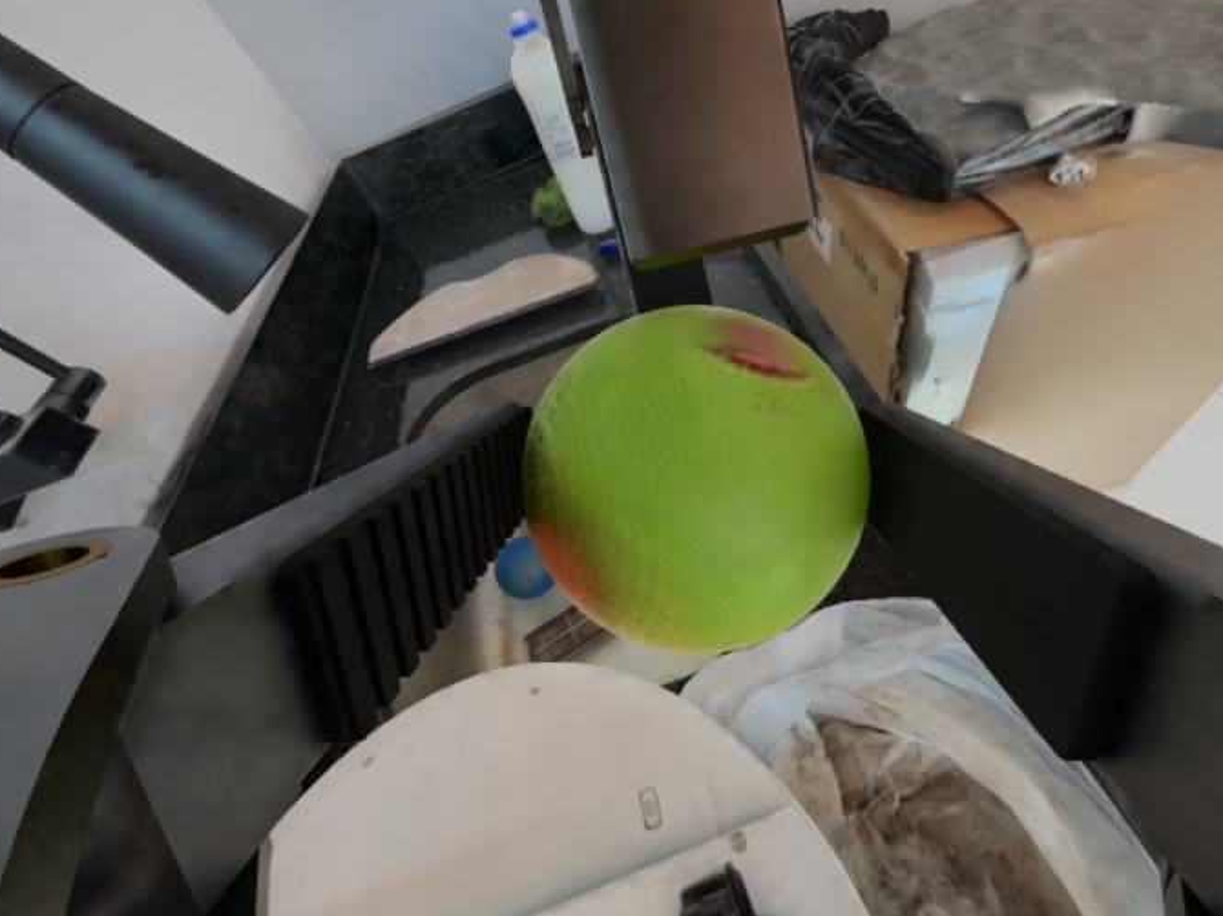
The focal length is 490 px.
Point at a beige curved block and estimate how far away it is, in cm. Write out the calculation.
Pixel: (535, 274)
Endpoints: (376, 338), (587, 262)
Span in the image = sqrt((587 - 376)**2 + (338 - 262)**2) = 224 px
Physical span ~ 27.9 cm
Distance = focal length * physical span / span in the image = 490 * 27.9 / 224 = 61.0 cm
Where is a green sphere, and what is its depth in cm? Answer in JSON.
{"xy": [639, 493], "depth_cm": 7.0}
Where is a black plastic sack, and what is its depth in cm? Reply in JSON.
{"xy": [847, 134], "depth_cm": 61.5}
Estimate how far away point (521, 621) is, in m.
0.53
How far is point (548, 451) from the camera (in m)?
0.08
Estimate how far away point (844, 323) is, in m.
0.83
